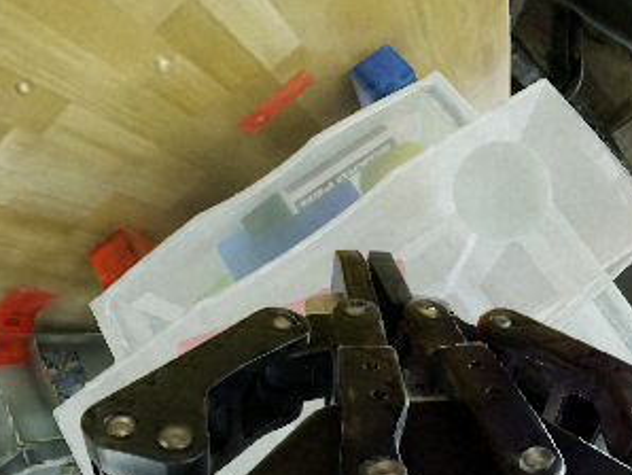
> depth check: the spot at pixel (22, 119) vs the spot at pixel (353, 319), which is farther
the spot at pixel (22, 119)
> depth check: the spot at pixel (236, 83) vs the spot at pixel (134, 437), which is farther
the spot at pixel (236, 83)
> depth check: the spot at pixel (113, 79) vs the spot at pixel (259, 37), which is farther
the spot at pixel (259, 37)
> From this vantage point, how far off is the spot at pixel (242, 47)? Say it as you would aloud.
two hundred eighty-five millimetres
